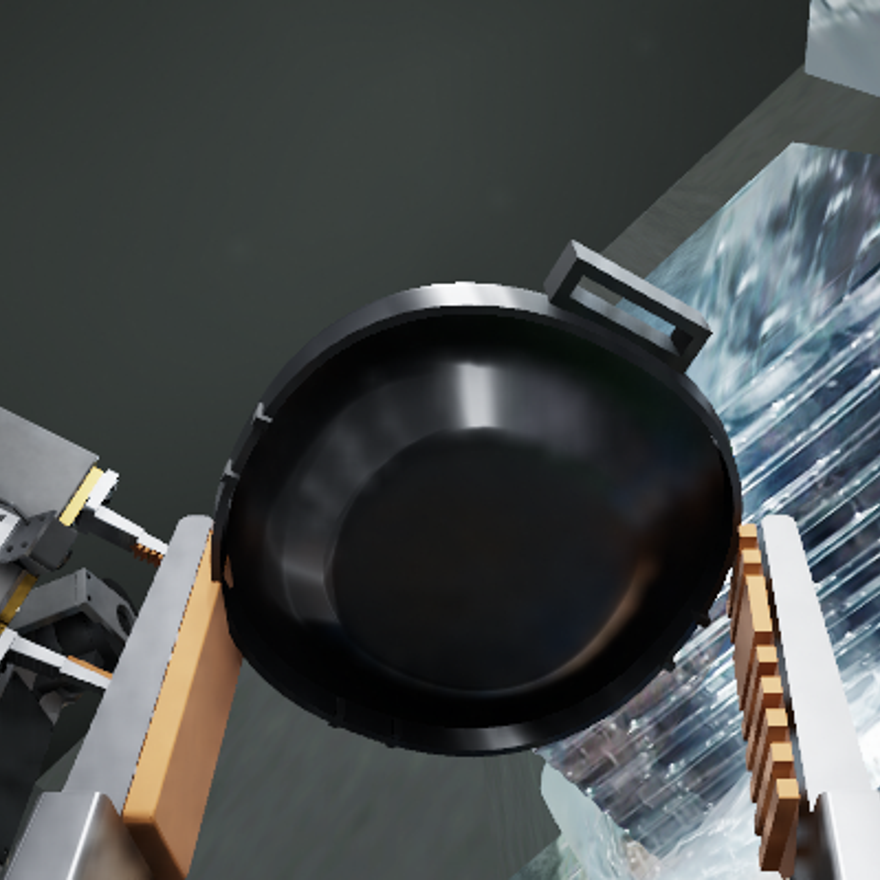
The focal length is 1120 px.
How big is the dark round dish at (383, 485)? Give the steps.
True size: about 6.4 cm
Edges: (222, 594), (729, 441)
Size in pixels = sqrt((729 - 222)^2 + (594 - 441)^2) = 530 px
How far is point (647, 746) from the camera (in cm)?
66.1
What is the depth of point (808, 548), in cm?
62.6
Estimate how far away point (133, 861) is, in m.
0.11
